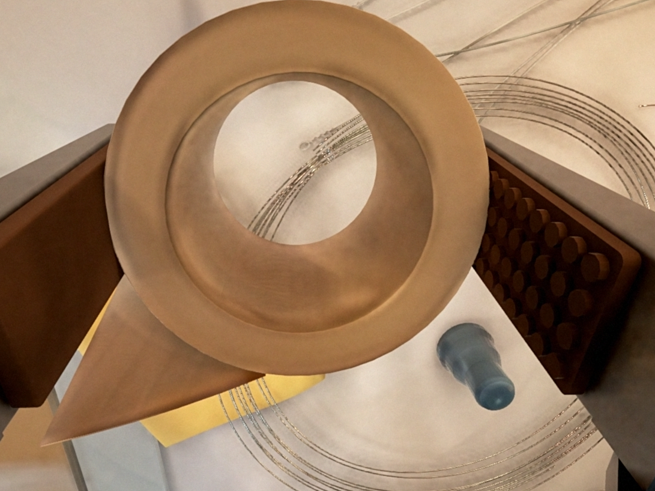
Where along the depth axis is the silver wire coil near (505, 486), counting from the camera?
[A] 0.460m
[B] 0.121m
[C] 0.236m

C

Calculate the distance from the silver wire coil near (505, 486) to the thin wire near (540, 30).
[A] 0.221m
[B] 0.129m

A

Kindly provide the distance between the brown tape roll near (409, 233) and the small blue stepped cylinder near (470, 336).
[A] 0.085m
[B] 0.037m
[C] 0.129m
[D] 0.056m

C

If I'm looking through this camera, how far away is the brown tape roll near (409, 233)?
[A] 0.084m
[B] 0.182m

A

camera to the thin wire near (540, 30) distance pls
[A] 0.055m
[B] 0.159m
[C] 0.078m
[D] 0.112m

B

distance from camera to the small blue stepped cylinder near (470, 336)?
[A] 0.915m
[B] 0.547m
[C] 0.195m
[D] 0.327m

C

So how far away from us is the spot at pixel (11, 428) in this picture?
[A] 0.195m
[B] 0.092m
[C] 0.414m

A

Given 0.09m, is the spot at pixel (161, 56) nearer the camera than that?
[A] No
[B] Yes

B

